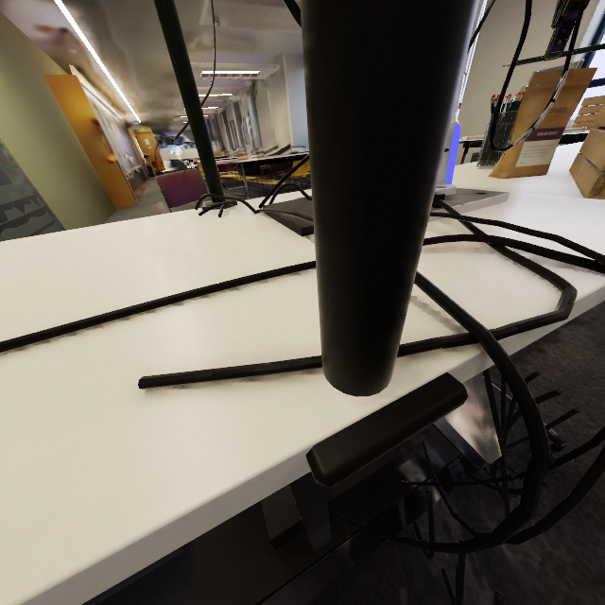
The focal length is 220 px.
From where the picture was taken, pixel (298, 560) is about 0.50 m away.
distance from pixel (298, 560) to pixel (571, 113) is roughly 1.19 m
From where the picture was taken, pixel (571, 113) is about 0.51 m away.
When pixel (233, 295) and pixel (590, 396) are compared by camera distance, the farther is pixel (590, 396).
